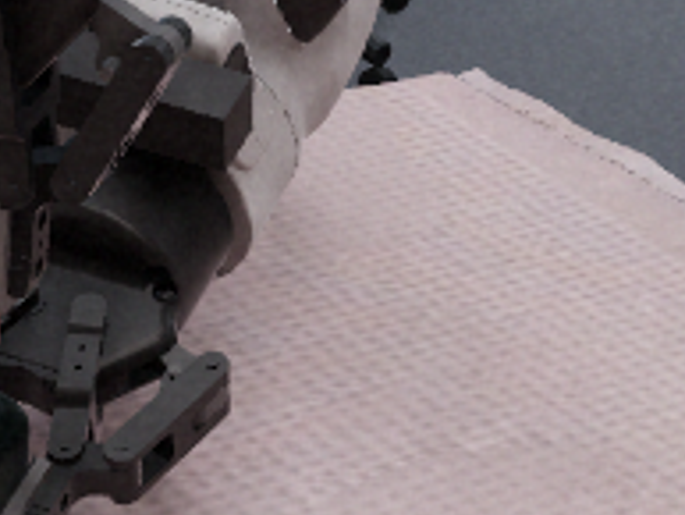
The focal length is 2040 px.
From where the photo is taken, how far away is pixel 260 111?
0.771 meters

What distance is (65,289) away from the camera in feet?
2.418

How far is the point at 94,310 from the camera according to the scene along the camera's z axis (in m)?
0.719

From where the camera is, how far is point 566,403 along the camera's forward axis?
2.784 feet

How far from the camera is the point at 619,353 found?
0.891 meters

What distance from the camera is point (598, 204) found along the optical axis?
1018 millimetres

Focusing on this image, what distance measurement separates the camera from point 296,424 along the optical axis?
0.808m

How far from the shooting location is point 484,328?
0.894 meters
